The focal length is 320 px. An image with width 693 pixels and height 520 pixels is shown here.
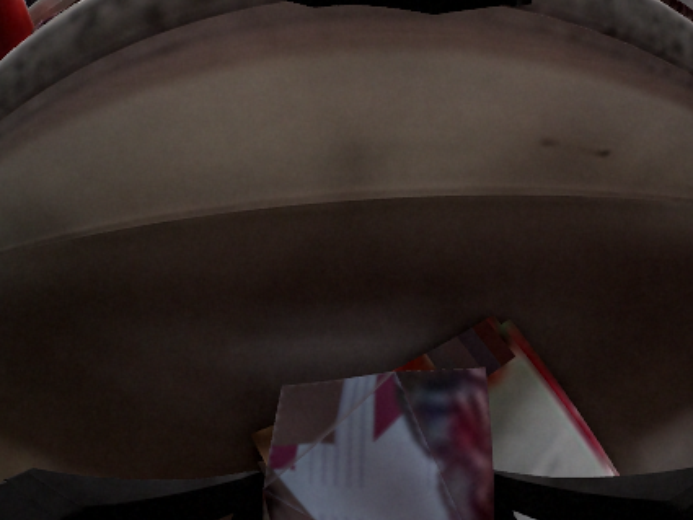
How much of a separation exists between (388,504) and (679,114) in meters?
0.325

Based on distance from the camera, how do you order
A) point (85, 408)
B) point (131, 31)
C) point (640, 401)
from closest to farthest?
point (131, 31), point (640, 401), point (85, 408)

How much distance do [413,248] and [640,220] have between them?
0.216 metres

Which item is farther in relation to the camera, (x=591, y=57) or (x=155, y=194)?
(x=155, y=194)

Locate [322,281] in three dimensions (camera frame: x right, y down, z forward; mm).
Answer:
(-14, 12, 186)

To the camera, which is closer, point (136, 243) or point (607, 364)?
point (607, 364)

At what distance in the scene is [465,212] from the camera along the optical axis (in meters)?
0.208

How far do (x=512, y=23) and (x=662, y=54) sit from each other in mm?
94

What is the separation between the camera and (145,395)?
0.152m

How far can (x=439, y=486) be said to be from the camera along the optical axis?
7.4 centimetres

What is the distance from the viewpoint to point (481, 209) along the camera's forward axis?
8.23 inches

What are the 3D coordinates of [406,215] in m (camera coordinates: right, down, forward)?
(0.040, -0.029, 0.209)

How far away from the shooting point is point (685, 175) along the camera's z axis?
19.0cm

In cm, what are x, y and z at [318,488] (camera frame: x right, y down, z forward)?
(-1.0, 7.0, 8.1)

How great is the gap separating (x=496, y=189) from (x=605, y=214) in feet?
0.327

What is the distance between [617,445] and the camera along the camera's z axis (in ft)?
0.371

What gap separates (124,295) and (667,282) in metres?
0.410

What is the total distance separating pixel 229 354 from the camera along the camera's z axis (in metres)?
0.165

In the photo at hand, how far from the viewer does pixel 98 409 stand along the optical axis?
0.146 meters

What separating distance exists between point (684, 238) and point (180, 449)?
0.428 m

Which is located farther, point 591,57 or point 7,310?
point 7,310

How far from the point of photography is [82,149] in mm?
168

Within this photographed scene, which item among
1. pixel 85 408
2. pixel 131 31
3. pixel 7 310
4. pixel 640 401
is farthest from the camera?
pixel 7 310
